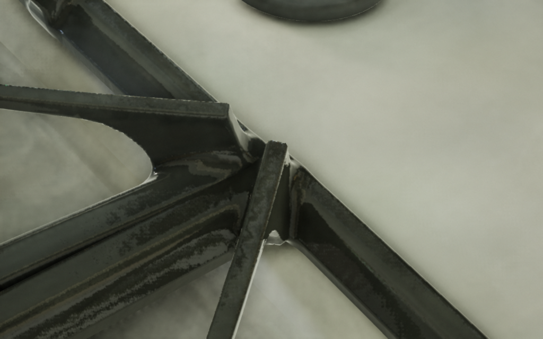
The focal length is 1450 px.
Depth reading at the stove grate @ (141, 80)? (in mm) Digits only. 504
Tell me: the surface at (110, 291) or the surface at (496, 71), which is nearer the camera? surface at (110, 291)
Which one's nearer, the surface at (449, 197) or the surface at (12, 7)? surface at (449, 197)
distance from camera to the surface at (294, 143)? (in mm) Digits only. 488
